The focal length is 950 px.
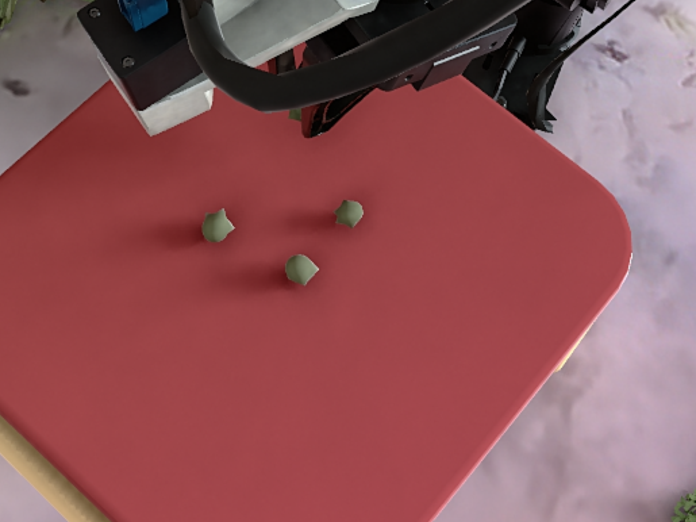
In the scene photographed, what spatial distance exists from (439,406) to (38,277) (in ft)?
0.609

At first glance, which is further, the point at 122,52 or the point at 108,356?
the point at 108,356

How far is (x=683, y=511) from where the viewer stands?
67.4 cm

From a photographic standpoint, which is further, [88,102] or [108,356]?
[88,102]

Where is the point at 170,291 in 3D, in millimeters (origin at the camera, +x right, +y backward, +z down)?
(-79, -420, 14)

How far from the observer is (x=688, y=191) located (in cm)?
76.6

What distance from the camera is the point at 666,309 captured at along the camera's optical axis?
72.7 cm

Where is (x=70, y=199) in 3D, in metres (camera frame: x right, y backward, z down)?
(-0.127, -0.430, -0.028)

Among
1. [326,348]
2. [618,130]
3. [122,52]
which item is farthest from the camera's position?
[618,130]

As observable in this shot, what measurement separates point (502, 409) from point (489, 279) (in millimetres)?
60

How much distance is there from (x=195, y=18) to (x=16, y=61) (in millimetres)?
527

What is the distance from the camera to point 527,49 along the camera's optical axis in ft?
2.498

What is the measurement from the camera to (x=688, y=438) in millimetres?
693

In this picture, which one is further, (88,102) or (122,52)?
(88,102)

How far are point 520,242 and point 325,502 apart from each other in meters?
0.151

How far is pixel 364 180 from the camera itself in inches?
17.76

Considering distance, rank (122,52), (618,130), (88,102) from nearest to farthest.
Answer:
(122,52), (88,102), (618,130)

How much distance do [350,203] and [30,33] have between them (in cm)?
43.3

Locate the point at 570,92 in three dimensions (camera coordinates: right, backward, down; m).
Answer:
(0.180, -0.786, -0.136)

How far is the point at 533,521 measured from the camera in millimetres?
658

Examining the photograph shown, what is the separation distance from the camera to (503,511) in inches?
25.92

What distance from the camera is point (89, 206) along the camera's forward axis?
43.0 cm

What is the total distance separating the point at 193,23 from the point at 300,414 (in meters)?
0.197
